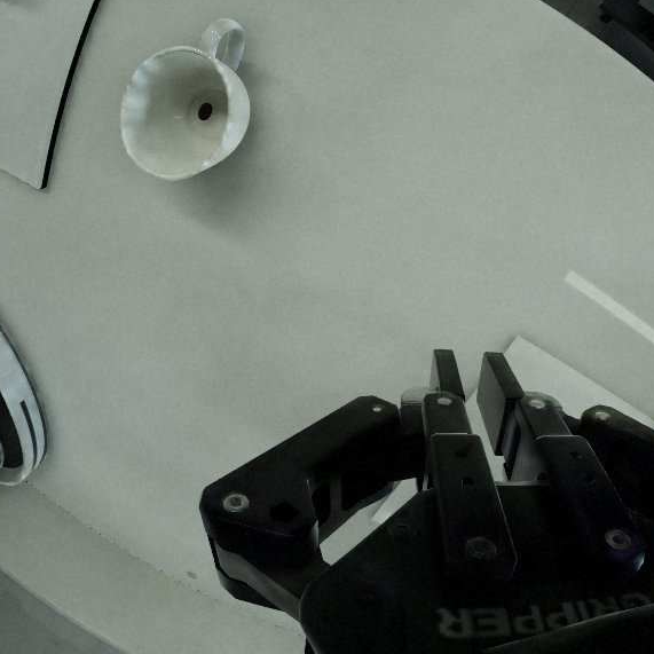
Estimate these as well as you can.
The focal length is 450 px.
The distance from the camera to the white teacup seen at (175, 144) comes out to 0.208 m.
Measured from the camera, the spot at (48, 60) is 0.196 m away.
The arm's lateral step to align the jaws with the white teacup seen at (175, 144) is 0.144 m to the left.
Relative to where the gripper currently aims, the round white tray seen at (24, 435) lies 0.350 m to the left and 0.116 m down.
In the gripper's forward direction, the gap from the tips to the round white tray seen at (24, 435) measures 0.088 m.
